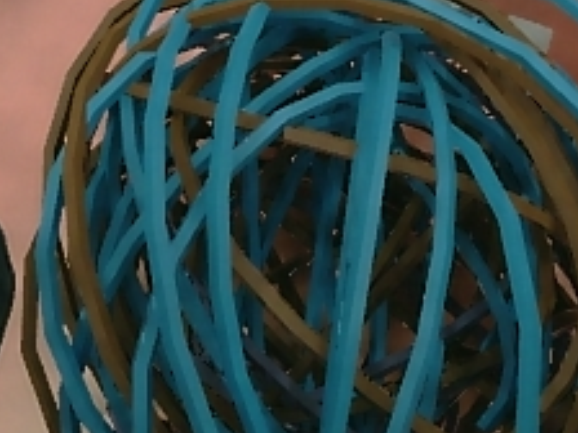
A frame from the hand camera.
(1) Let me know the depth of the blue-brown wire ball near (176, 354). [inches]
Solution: About 4.7 inches.
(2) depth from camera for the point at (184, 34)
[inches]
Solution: About 5.3 inches.
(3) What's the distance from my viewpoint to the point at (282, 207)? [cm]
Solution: About 16.0 centimeters.
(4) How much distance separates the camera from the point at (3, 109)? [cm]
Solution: About 20.4 centimeters.
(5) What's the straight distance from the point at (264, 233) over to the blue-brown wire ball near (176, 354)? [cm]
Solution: About 4.3 centimeters.
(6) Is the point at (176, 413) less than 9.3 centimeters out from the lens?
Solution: No.
